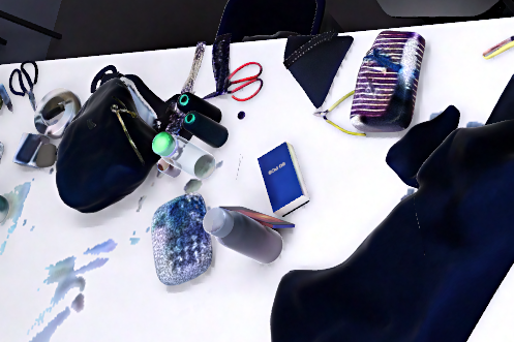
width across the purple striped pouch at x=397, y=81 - 0.4 ft
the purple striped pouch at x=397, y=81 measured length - 0.7 ft
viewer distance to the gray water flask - 7.8 ft
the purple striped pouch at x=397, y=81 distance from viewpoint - 7.7 ft
